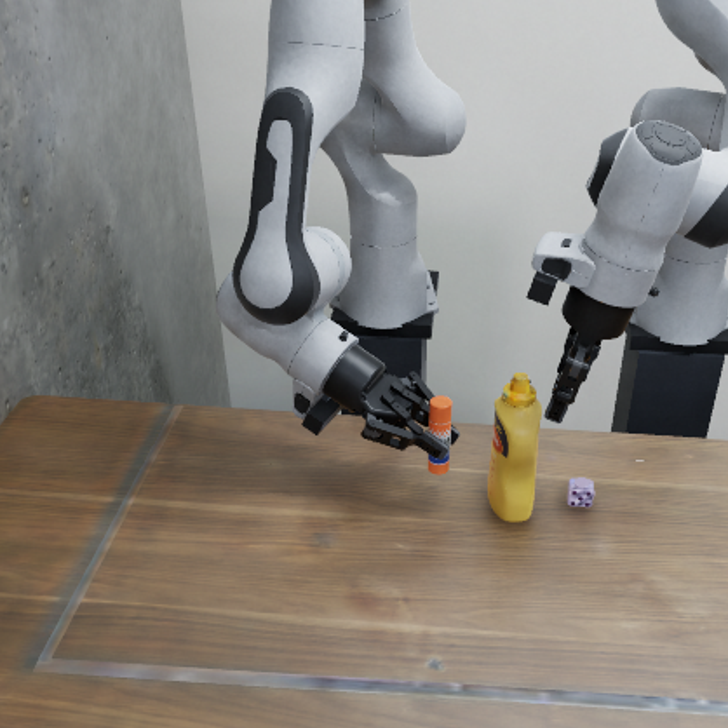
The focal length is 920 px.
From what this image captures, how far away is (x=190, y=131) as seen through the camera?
2.08 meters

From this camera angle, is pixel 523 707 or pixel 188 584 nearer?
pixel 523 707

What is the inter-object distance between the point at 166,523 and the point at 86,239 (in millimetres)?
631

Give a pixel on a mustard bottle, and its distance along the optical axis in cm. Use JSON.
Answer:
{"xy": [504, 471], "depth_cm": 111.9}

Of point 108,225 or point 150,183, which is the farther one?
point 150,183

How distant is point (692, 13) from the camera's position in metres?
0.99

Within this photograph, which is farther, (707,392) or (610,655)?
(707,392)

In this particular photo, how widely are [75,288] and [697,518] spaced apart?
1045 mm

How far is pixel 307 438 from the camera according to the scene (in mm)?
1313

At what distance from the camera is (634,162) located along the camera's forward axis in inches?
34.93

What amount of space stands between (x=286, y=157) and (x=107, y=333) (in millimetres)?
795

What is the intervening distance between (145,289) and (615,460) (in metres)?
1.03

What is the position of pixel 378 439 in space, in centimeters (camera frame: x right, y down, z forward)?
(1.9, 9.3, 112.2)

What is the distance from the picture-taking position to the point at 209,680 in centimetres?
96.3

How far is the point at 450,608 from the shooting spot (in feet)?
3.39

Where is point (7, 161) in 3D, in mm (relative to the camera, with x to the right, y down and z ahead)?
(-497, -284, 1338)

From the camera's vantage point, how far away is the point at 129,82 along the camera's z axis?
5.704 feet

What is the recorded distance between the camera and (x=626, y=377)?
160.8cm
